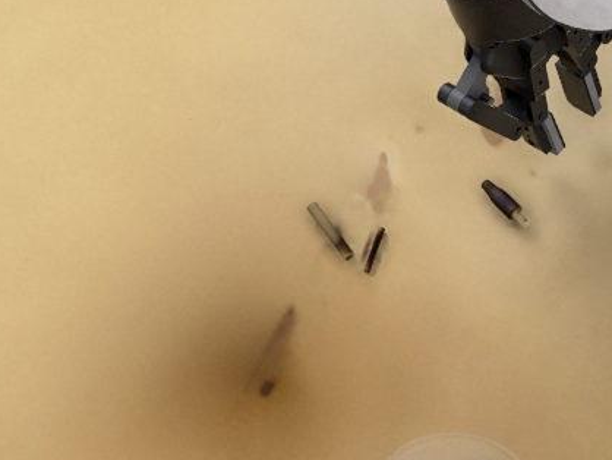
### what depth is the spot at (599, 235) at
I need it in meters.
1.46 metres

### How far do you reckon the sleeve at (318, 216) is from the spot at (157, 402)? I need it in meters.
0.15 metres

### Say the depth of the sleeve at (318, 216). I need it in meters.
1.47 metres

### How far back from the lens is the spot at (54, 320)? I need it in meters.
1.45 metres

### How far away from the viewer does the spot at (157, 402) sit? I need it in meters.
1.42 metres

### In this picture, how far from the camera is the spot at (25, 270)? I need it in meters.
1.47 metres

### Tell me if the spot at (151, 8) is nearer to the camera than 3 metres. Answer yes or no.
Yes

### What distance separates the spot at (283, 407) from the camera? I need it in meters.
1.41 metres

